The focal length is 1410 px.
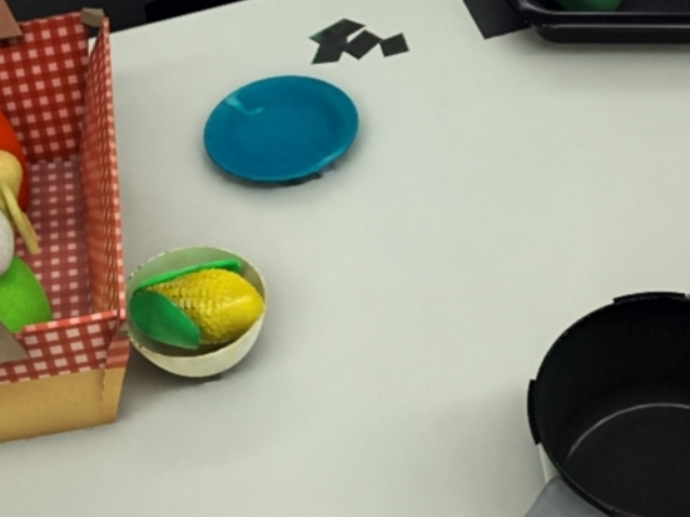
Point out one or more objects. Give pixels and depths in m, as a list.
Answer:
- blue disc [294,132]: 0.891 m
- toy corn [227,312]: 0.739 m

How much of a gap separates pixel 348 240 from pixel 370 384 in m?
0.106

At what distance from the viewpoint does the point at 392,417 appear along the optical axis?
29.25 inches

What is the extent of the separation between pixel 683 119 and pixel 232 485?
14.28 inches

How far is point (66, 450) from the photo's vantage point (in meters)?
0.745

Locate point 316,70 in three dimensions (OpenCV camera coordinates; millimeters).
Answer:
(-19, -126, 937)

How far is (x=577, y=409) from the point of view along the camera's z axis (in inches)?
27.98

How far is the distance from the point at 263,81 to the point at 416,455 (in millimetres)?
300

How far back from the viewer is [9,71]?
85.2 centimetres

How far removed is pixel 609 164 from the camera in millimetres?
854

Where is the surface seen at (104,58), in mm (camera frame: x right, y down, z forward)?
(-140, -117, 808)

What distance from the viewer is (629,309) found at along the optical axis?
66.7 cm

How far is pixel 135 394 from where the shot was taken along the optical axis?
30.15 inches

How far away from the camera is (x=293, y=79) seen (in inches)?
36.06
